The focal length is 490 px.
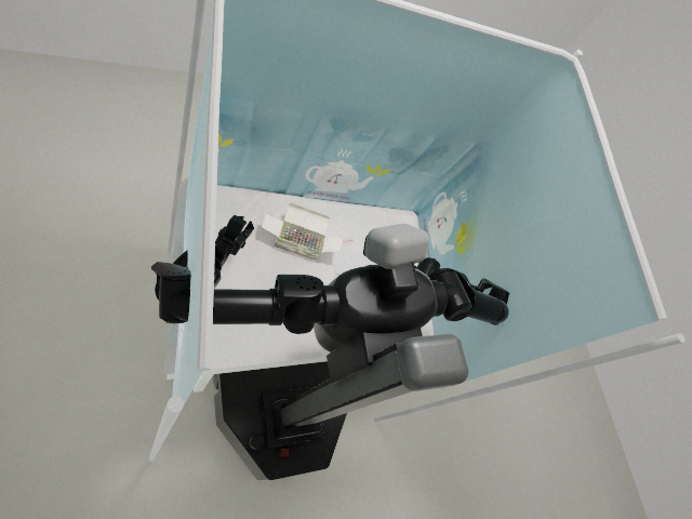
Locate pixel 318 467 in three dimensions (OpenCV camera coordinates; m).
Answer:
(-0.117, 0.883, 2.061)

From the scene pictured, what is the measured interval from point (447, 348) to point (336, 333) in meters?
0.317

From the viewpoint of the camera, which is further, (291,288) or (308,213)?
(308,213)

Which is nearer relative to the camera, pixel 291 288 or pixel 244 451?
pixel 291 288

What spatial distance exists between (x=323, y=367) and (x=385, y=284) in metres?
1.136

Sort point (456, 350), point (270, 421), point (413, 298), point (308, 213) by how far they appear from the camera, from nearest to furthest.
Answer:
point (456, 350) → point (413, 298) → point (308, 213) → point (270, 421)

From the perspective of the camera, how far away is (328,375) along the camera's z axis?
2236 mm

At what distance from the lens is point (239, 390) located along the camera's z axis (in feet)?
6.781

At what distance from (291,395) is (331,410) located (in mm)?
666

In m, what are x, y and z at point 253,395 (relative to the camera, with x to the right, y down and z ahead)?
(-0.396, 0.581, 2.081)

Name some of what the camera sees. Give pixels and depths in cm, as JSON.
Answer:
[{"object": "chalk box", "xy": [276, 227], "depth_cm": 183.7}]

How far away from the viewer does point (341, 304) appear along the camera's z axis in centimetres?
121.6

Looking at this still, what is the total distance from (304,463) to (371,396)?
3.249 ft

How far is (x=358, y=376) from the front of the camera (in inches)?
50.79

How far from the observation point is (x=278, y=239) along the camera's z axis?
183.8cm

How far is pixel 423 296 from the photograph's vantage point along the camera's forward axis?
1.299m

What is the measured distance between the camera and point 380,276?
1.240 metres

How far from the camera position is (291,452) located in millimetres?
2046
